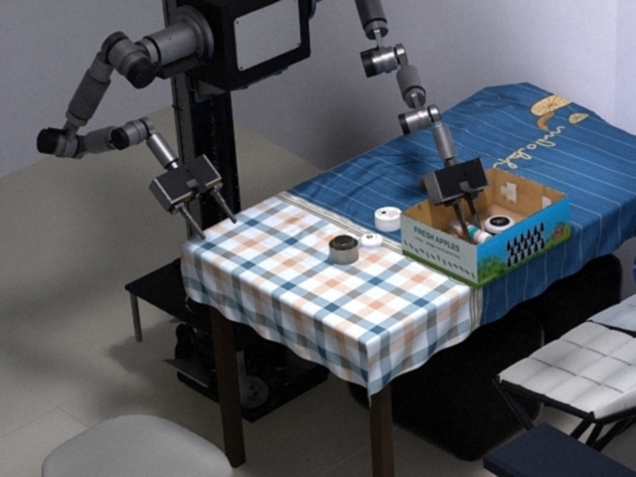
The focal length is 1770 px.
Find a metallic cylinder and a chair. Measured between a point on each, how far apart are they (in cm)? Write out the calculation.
Metallic cylinder: pixel (341, 257), depth: about 432.8 cm
Chair: pixel (604, 377), depth: about 422.1 cm
Offset across the image: about 68.7 cm
Depth offset = 432.8 - 422.1 = 10.7 cm
Total distance = sqrt(offset across the image^2 + depth offset^2) = sqrt(68.7^2 + 10.7^2) = 69.5 cm
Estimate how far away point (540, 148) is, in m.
4.827
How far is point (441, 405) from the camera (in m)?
4.685
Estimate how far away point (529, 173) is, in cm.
470.3
